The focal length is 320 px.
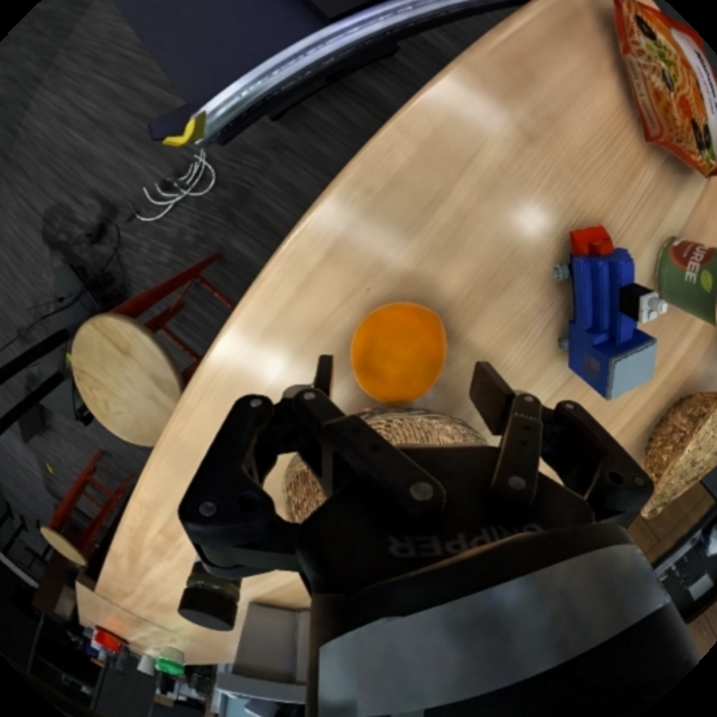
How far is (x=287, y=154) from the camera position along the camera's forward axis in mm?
970

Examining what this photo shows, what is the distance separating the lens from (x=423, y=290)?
199 millimetres

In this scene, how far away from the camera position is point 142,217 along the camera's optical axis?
1025 millimetres

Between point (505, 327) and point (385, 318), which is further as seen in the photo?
point (505, 327)

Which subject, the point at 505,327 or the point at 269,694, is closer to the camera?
the point at 505,327

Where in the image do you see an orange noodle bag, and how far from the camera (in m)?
(649, 137), 0.136 m

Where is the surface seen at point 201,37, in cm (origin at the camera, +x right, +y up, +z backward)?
(-16.2, 33.2, -18.3)

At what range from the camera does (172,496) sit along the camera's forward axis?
0.920ft

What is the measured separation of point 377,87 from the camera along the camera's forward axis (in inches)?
34.06

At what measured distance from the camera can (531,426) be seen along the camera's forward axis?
0.093 meters

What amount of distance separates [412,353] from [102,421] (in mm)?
816

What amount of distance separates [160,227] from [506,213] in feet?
4.336

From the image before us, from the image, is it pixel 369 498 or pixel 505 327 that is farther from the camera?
pixel 505 327

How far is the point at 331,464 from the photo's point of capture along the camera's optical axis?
9.4 centimetres

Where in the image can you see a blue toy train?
(630, 353)

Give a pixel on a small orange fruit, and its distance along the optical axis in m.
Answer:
(402, 333), 0.162 m

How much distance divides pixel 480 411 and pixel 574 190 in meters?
0.170

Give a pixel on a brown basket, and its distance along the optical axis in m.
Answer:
(694, 409), 0.215 m

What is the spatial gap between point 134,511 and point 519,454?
42.0cm

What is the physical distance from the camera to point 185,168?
3.149ft

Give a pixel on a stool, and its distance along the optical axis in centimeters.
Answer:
[121,393], 57.5 centimeters

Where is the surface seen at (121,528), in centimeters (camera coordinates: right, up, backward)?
(-32.8, -24.2, -32.0)
